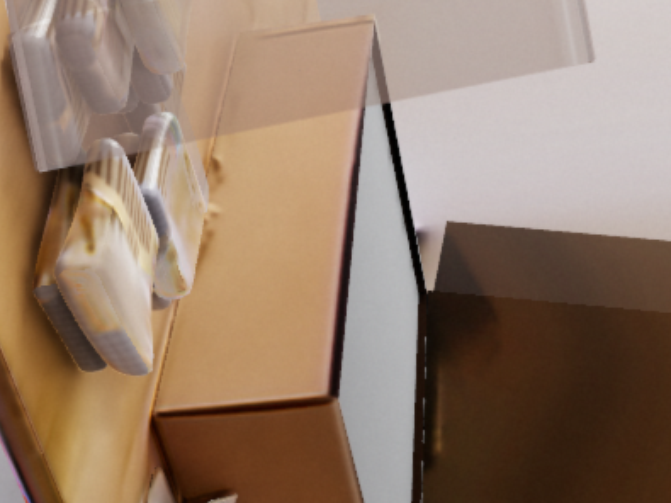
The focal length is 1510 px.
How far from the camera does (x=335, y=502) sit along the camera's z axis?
72.1 cm

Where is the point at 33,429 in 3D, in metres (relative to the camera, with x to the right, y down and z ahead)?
(-0.112, 0.066, 0.551)

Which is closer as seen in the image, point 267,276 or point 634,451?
point 267,276

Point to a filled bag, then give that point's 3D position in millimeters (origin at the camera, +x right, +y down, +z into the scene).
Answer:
[102,301], at (-87, 19, 559)

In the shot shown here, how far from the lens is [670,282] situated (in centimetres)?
112.4

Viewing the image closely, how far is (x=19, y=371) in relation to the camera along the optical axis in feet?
1.782

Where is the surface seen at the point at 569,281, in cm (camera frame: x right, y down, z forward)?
(17.0, 2.2, 111.6)

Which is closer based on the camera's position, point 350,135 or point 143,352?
point 143,352

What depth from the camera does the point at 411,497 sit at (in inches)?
36.93

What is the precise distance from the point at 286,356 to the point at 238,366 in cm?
2.3

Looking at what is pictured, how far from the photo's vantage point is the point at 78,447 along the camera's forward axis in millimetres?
598

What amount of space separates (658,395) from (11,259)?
0.589 m

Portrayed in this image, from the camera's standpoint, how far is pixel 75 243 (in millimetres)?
553

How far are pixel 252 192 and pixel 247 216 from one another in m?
0.021

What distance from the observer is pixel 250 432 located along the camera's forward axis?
69.6 centimetres

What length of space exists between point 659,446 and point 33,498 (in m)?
0.524

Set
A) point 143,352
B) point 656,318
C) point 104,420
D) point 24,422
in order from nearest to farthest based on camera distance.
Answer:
point 24,422, point 143,352, point 104,420, point 656,318

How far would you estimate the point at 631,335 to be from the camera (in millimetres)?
1068
